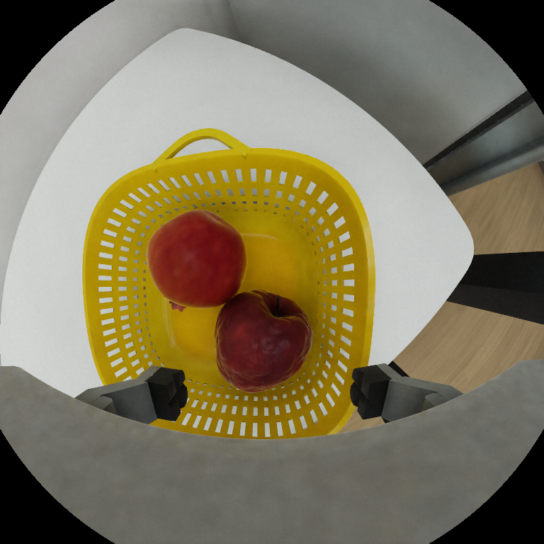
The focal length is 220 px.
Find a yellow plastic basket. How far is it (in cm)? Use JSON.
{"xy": [290, 271], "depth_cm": 18.3}
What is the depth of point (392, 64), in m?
0.138
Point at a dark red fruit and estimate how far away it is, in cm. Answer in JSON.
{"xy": [277, 342], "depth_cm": 11.7}
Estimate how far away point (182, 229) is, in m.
0.119
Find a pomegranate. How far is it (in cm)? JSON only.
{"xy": [181, 257], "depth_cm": 11.4}
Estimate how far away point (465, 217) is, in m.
0.839
